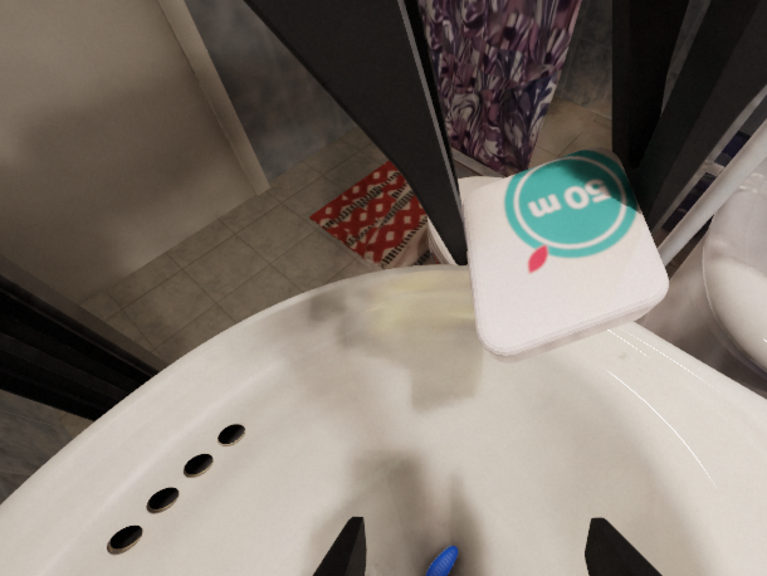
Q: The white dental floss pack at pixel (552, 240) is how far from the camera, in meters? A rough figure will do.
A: 0.08 meters
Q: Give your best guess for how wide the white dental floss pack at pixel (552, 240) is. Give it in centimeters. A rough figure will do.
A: 4 centimeters
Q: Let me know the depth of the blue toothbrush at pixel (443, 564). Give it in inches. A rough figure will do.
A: 11 inches
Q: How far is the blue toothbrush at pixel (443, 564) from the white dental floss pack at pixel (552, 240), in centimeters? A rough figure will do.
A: 30 centimeters
